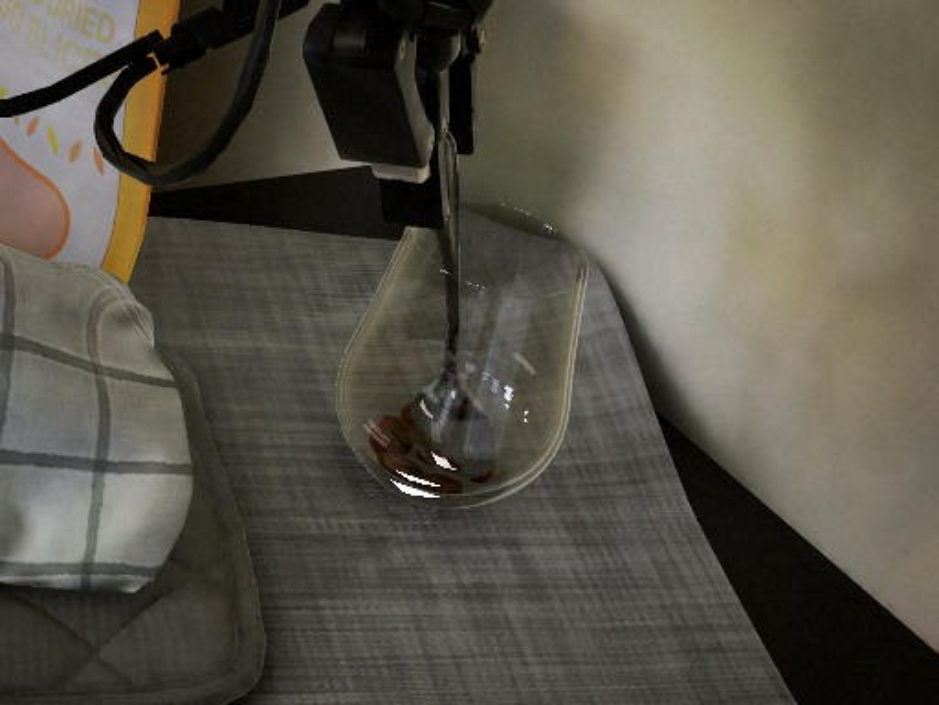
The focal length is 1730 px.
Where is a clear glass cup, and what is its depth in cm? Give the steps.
Location: (435, 388)
Endpoints: (403, 497), (540, 218)
Apparent size = √((540 - 403)² + (497 - 218)²) = 311 px
Physical size ≈ 12.0 cm
Depth = focal length × physical size / apparent size = 1730 × 12.0 / 311 = 66.8 cm
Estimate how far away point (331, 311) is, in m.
0.790
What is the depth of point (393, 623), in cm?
62.5
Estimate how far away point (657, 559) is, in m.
0.695
